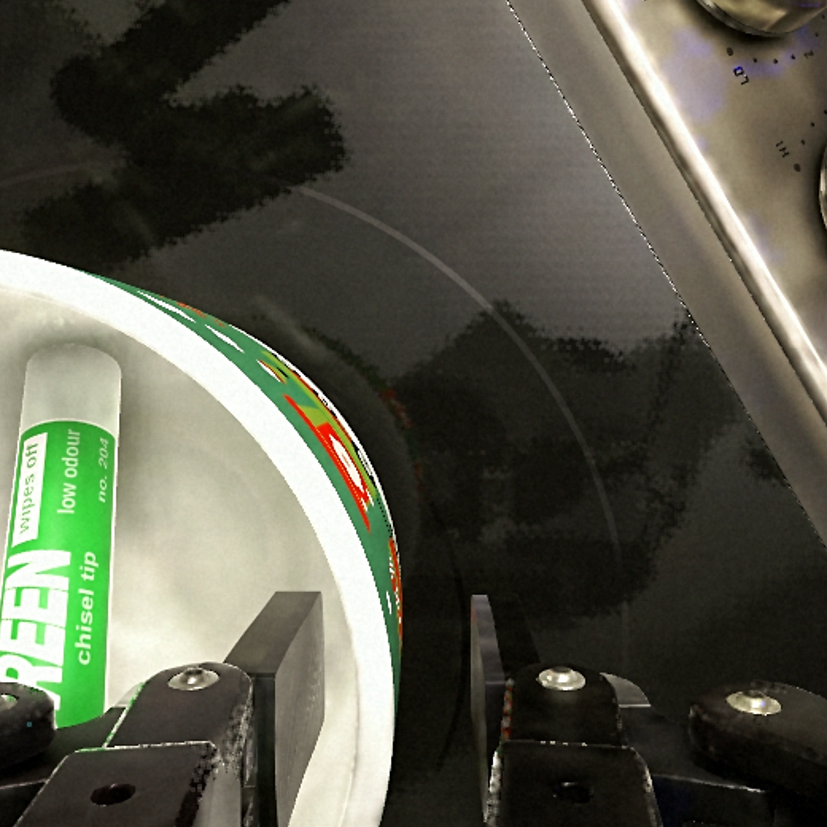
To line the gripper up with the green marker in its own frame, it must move 2 cm up.
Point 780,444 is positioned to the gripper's right.
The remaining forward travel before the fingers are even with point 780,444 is 6 cm.
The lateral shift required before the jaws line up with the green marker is 6 cm to the left.
